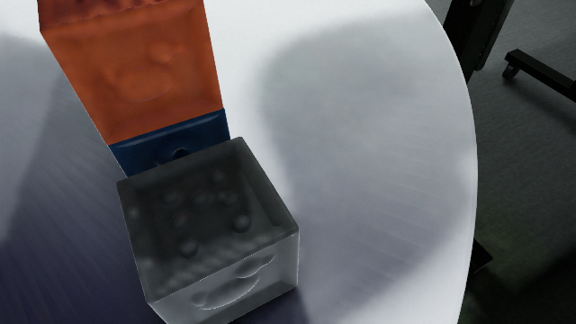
estimated 3D distance, the grey cube at (229, 242) to the point at (103, 31) (m): 0.086
spatial distance the point at (556, 142) to the point at (216, 227) (m): 1.487
distance the point at (517, 318) to the point at (73, 169) (m): 1.015
sensor-to-point at (236, 49) distance (m): 0.296
nearer the camera, the point at (73, 169) or the grey cube at (229, 242): grey cube at (229, 242)
